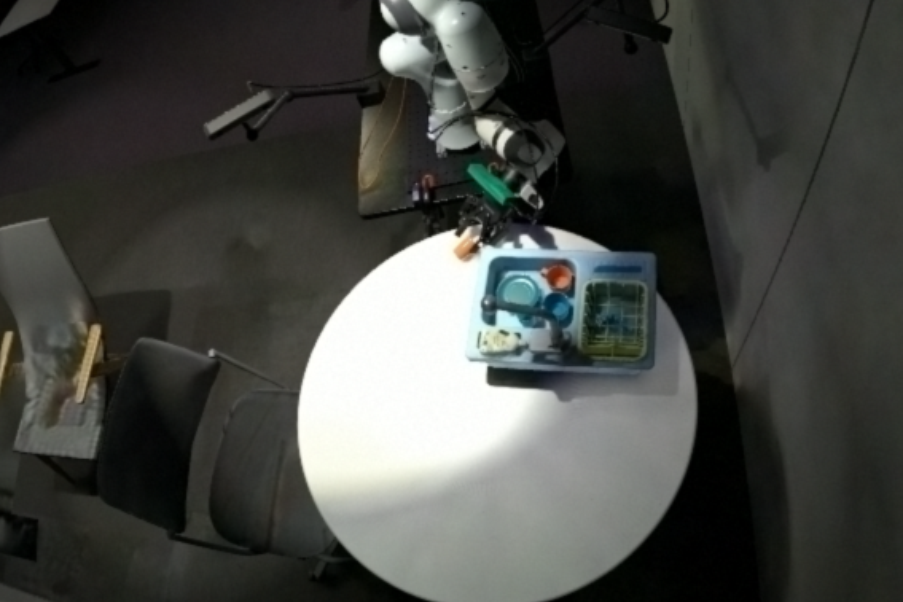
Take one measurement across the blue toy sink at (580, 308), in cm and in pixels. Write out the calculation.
Real span ~ 39.2 cm
Opposite edges: (471, 304), (656, 311)
Span in pixels = sqrt((656 - 471)**2 + (311 - 304)**2) = 185 px
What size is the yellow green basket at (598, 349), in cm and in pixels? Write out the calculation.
Real span ~ 14.0 cm
Opposite edges: (580, 319), (648, 322)
Span in pixels = sqrt((648 - 580)**2 + (322 - 319)**2) = 68 px
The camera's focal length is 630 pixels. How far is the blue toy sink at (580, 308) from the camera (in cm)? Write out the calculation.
Depth = focal length * real span / span in pixels = 630 * 39.2 / 185 = 133.5 cm
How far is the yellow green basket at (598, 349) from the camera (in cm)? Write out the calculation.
Depth = focal length * real span / span in pixels = 630 * 14.0 / 68 = 129.7 cm
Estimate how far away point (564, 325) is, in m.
1.358
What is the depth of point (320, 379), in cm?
141.0
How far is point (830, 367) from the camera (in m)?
1.243
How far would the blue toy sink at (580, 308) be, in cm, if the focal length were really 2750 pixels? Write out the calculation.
Depth = focal length * real span / span in pixels = 2750 * 39.2 / 185 = 582.7 cm
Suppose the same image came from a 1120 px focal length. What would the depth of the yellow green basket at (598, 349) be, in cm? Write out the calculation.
Depth = focal length * real span / span in pixels = 1120 * 14.0 / 68 = 230.6 cm
